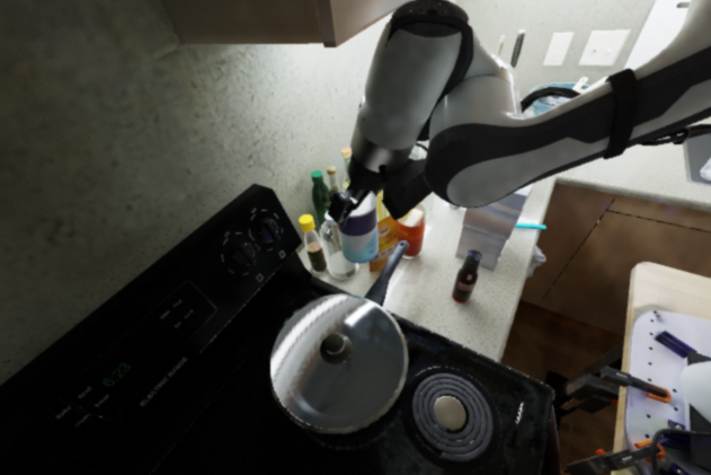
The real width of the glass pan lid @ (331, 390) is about 11 inches.
